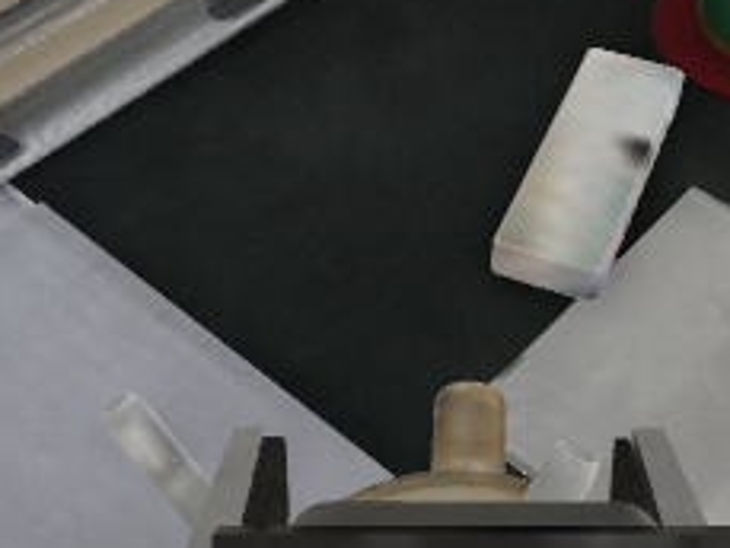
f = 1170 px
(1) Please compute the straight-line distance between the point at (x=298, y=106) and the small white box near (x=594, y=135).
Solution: around 10.9 centimetres
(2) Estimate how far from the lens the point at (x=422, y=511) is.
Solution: around 7.1 centimetres
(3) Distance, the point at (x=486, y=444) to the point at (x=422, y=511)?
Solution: around 17.5 centimetres
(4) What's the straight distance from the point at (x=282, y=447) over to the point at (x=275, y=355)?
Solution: around 20.3 centimetres
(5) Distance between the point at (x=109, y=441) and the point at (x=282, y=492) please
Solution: around 19.5 centimetres
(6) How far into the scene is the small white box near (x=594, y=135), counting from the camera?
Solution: around 39.6 centimetres
